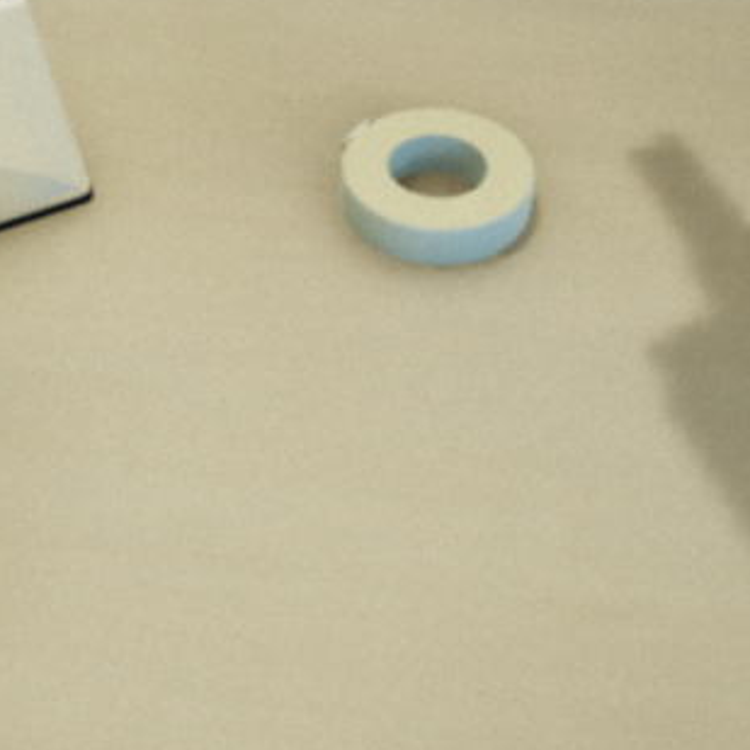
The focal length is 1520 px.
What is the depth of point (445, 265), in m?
0.362
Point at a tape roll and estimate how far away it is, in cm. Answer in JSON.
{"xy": [401, 146], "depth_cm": 37.7}
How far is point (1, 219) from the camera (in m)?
0.374
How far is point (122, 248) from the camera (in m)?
0.370
